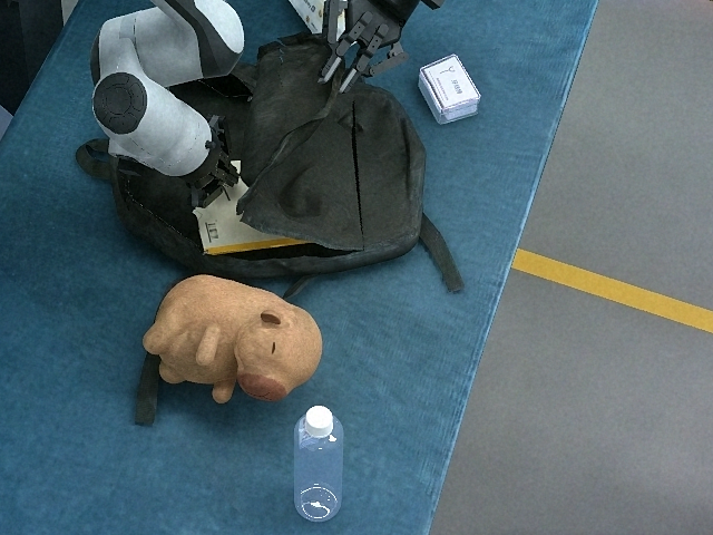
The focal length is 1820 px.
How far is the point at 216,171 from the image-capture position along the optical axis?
235.8 cm

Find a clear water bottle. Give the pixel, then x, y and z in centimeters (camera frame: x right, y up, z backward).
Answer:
(321, 458), at (-4.0, -21.8, -207.8)

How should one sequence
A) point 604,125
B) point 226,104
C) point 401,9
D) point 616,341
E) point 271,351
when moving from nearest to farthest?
point 271,351
point 401,9
point 226,104
point 616,341
point 604,125

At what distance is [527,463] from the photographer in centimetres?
315.2

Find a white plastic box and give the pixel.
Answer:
(452, 105)

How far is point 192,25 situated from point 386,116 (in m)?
0.458

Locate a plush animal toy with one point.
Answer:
(259, 336)

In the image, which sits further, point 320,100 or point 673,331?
point 673,331

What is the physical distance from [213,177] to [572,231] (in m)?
1.241

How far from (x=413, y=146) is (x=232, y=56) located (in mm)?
383

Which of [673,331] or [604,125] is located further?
[604,125]

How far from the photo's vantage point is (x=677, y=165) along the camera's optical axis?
3565 millimetres

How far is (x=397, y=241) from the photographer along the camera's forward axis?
2.386 metres

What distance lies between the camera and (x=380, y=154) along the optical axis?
248.0 cm

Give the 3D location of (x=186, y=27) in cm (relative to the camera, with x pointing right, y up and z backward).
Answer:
(-19.8, 28.0, -212.5)

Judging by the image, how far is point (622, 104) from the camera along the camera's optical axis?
11.976 ft

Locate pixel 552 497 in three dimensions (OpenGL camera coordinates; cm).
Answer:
(33.5, -39.4, -311.5)

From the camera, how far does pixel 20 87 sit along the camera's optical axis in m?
2.818

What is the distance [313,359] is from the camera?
7.205ft

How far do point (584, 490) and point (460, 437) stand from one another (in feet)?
0.762
